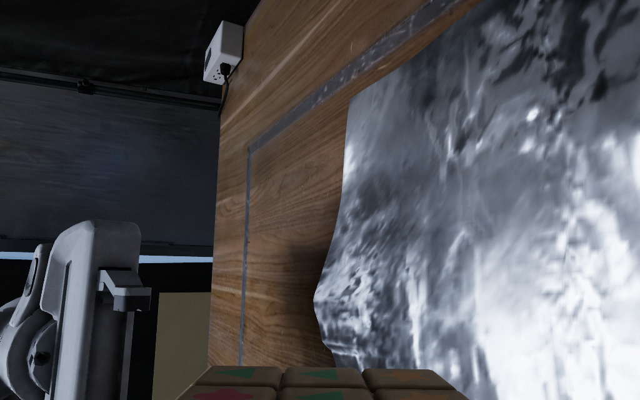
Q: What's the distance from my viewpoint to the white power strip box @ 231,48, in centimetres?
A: 82.0 cm.
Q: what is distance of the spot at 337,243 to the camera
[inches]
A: 16.5 in.
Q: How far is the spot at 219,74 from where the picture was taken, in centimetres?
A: 89.2 cm.
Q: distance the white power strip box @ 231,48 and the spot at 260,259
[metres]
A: 0.426 m.
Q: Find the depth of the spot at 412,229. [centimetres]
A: 34.1 cm.
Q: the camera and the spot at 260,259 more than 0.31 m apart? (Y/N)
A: Y.
